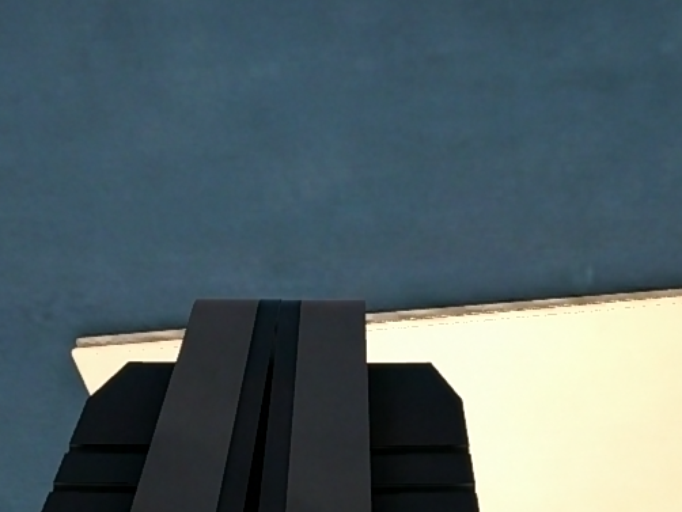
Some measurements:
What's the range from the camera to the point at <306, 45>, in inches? Estimated at 8.2 in.
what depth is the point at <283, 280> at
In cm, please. Close to 24.8 cm.
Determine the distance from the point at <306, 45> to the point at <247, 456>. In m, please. Just about 0.147 m.
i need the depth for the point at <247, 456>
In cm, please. Roughly 7.1 cm.
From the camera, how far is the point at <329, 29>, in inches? Approximately 8.1 in.
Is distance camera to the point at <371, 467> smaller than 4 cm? no
